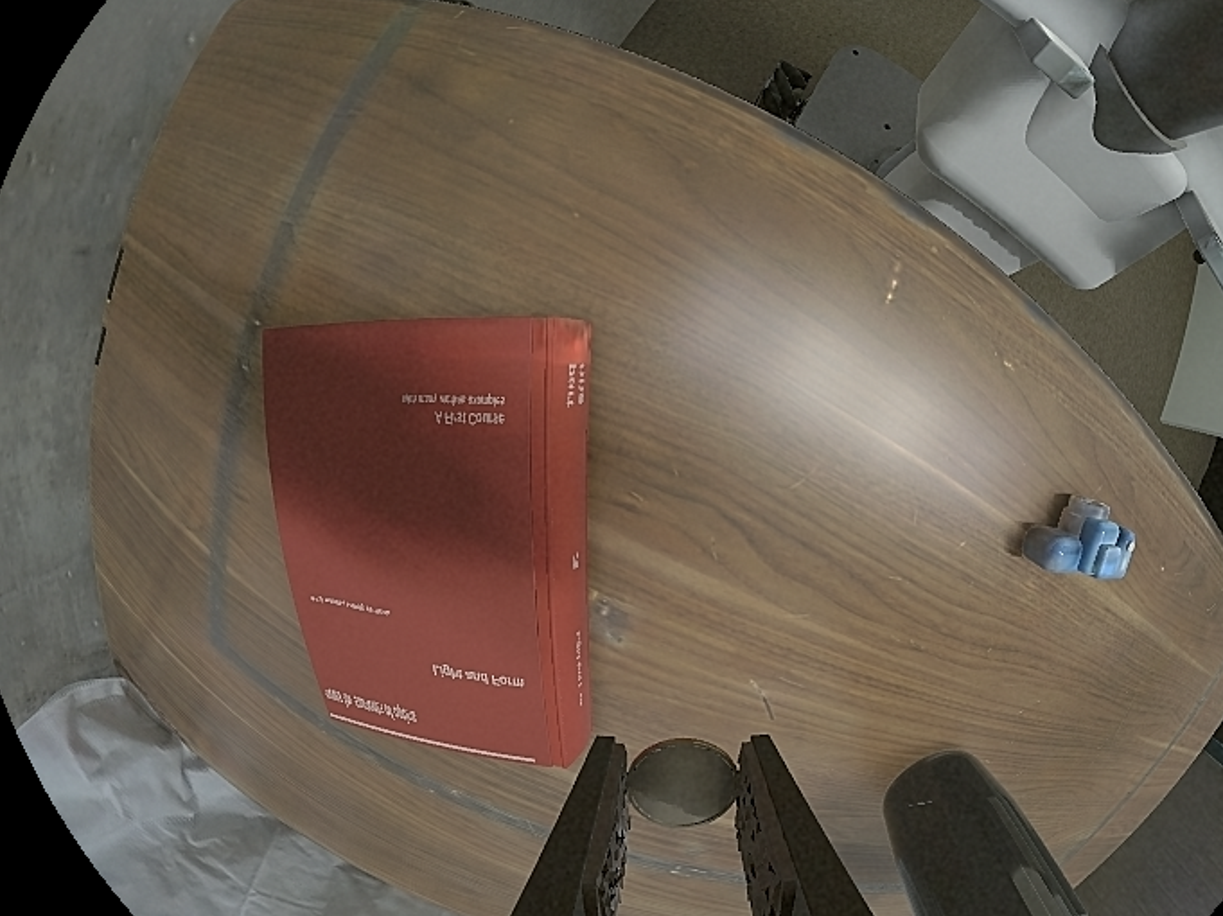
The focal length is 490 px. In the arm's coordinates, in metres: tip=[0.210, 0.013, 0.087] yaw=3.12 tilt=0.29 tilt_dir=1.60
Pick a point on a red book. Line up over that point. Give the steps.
Red book: pixel (451, 595)
Spot straight below the gripper: (671, 535)
Offset right in the picture ≈ -0.104 m
Offset up in the picture ≈ -0.017 m
Picture right, in the arm's axes = (cos(yaw), sin(yaw)) = (cos(3.12), sin(3.12)) = (-1.000, 0.022)
Picture up, in the arm's axes = (-sin(yaw), cos(yaw)) = (-0.022, -1.000)
Move = offset right * picture right + offset up * picture up = -0.104 * (-1.000, 0.022) + (-0.017) * (-0.022, -1.000) = (0.104, 0.015) m
New position = tip + move = (0.210, 0.013) + (0.104, 0.015) = (0.314, 0.028) m
Distance to move = sqrt(0.104^2 + 0.015^2) = 0.105 m
Lined up before the move (within 0.02 m)? 0.105 >= 0.02, so no
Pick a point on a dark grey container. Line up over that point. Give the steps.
Dark grey container: pixel (990, 895)
Spot straight below the gripper: (671, 535)
Offset right in the picture ≈ 0.168 m
Offset up in the picture ≈ -0.175 m
Picture right, in the arm's axes = (cos(yaw), sin(yaw)) = (cos(3.12), sin(3.12)) = (-1.000, 0.022)
Picture up, in the arm's axes = (-sin(yaw), cos(yaw)) = (-0.022, -1.000)
Move = offset right * picture right + offset up * picture up = 0.168 * (-1.000, 0.022) + (-0.175) * (-0.022, -1.000) = (-0.164, 0.179) m
New position = tip + move = (0.210, 0.013) + (-0.164, 0.179) = (0.046, 0.192) m
Distance to move = sqrt((-0.164)^2 + 0.179^2) = 0.243 m
Lined up before the move (within 0.02 m)? 0.243 >= 0.02, so no
